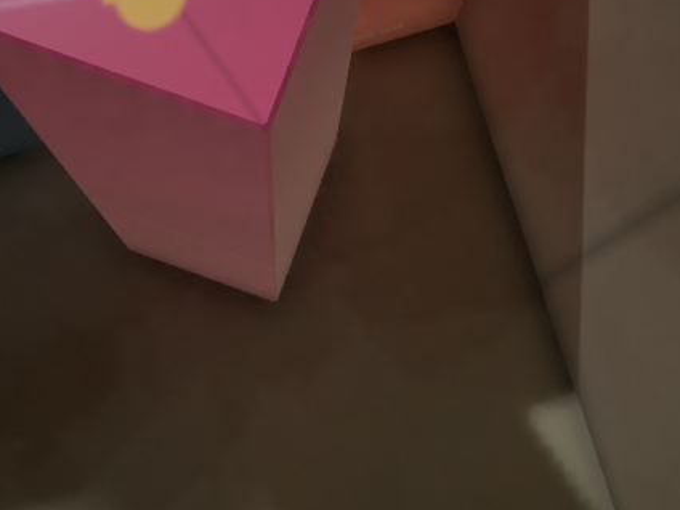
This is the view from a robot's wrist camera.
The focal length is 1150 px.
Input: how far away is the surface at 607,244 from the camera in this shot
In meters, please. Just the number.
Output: 0.293
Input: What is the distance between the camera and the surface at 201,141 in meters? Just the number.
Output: 0.184
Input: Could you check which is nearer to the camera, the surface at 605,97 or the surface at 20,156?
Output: surface at 605,97
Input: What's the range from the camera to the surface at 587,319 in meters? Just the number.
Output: 0.328
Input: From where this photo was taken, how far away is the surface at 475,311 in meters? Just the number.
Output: 0.366
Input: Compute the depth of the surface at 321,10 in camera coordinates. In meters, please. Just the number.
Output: 0.176
